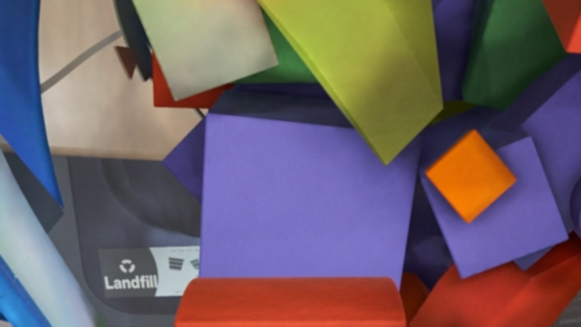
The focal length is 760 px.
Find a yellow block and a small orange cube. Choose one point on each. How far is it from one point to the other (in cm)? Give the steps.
Yellow block: at (369, 29), depth ≈ 21.4 cm
Small orange cube: at (476, 175), depth ≈ 23.1 cm
Offset across the image ≈ 5.3 cm
Depth offset = 23.1 - 21.4 = 1.7 cm
Distance = √(offset across the image² + depth offset²) = √(5.3² + 1.7²) = 5.6 cm
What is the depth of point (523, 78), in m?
0.279
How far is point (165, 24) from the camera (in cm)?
22.1
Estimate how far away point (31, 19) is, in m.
0.252
